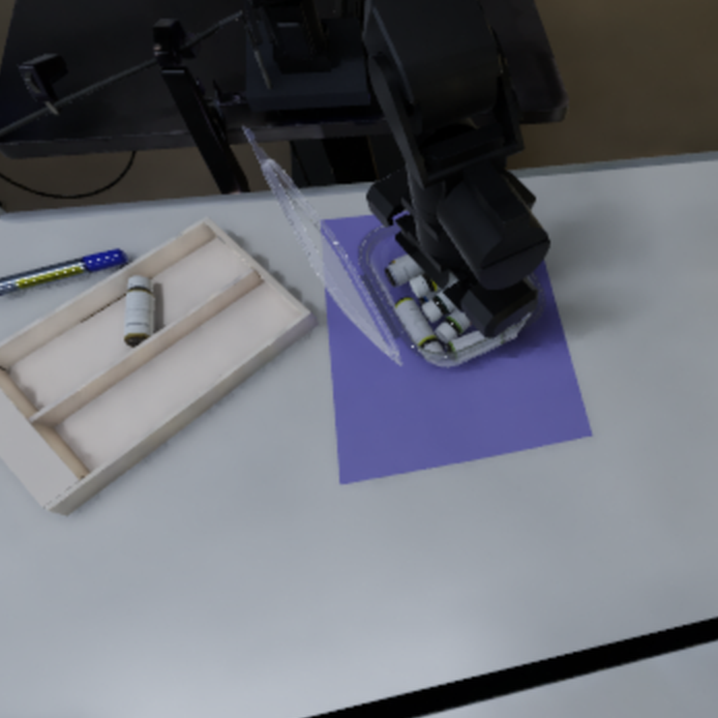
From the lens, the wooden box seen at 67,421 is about 62.2cm away.
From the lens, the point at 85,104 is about 79.0cm away.
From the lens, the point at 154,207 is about 74.0cm away.
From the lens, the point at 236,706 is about 46.1cm away.
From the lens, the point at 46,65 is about 72.7cm away.
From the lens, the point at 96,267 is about 69.3cm away.
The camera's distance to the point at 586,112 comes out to 163.8cm.
